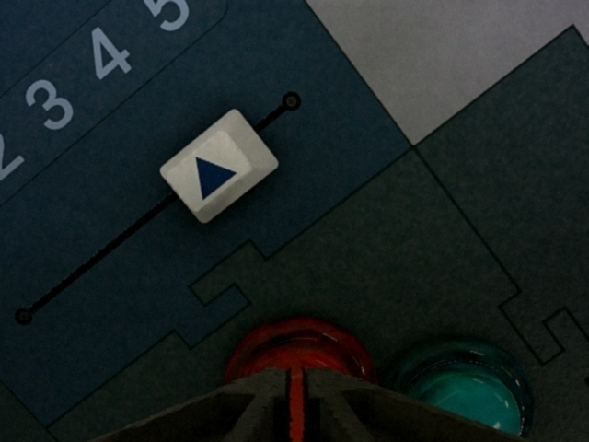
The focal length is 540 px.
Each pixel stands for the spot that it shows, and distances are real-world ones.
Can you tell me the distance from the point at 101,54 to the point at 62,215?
33 millimetres

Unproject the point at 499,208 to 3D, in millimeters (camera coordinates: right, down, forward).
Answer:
(41, -3, 109)

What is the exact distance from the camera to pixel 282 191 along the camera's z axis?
0.11 metres

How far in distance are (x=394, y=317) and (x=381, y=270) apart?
11mm

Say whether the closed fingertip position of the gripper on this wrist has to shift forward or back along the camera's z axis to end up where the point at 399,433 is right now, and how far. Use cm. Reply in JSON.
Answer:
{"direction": "back", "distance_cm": 2.8}

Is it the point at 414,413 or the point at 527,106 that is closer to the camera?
the point at 414,413

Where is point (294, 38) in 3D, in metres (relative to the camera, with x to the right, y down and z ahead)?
(0.000, -0.035, 0.104)

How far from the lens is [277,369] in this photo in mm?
85

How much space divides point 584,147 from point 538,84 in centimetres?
1.6

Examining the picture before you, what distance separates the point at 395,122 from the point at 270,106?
0.082ft

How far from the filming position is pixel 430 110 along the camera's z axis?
0.347ft

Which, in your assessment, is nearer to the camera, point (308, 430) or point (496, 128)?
point (308, 430)

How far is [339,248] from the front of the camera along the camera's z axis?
0.11 m

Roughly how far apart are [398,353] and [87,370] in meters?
0.07

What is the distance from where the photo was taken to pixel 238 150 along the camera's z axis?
9.2 cm

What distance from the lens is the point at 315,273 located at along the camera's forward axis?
0.367 feet

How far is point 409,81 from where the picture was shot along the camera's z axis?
10.5cm

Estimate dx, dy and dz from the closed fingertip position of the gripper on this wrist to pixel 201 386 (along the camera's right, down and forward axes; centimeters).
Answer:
(-2.1, 0.3, 2.4)

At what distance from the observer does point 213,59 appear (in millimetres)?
105

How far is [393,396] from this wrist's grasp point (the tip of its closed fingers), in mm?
31

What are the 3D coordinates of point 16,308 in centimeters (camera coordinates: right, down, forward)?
(-5.9, 1.9, 11.4)

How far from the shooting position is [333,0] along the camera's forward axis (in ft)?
0.34

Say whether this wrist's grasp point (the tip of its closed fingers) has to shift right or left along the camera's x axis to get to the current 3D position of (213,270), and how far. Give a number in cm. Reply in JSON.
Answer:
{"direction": "left", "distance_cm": 1.7}

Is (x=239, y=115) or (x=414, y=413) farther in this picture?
(x=239, y=115)

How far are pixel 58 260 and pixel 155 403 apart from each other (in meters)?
0.04
